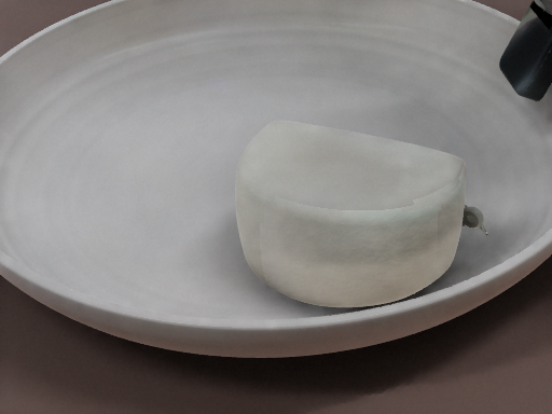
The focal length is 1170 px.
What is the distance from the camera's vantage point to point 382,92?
409 millimetres

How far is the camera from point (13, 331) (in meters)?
0.32

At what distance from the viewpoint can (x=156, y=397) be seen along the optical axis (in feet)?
0.98

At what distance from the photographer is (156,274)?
1.087ft

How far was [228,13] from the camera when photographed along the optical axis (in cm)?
43.4

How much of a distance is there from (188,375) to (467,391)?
7.2cm

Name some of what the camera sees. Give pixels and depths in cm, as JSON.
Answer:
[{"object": "white half-round block", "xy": [382, 217], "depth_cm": 29.5}]

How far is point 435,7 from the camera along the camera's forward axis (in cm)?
41.7

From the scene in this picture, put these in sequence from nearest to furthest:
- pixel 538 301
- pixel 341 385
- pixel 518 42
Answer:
pixel 341 385 → pixel 538 301 → pixel 518 42

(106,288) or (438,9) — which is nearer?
(106,288)

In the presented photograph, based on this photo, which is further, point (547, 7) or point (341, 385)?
point (547, 7)

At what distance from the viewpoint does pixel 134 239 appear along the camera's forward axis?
0.35 meters

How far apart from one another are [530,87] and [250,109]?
0.10 m

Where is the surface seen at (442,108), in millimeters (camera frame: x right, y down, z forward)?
(56, -33, 398)

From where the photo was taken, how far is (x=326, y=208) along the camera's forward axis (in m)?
0.30

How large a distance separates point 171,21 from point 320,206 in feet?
0.51

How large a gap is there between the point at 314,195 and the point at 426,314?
4.3 cm

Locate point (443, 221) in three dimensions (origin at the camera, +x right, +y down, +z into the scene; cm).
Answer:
(4.3, 0.4, 30.3)
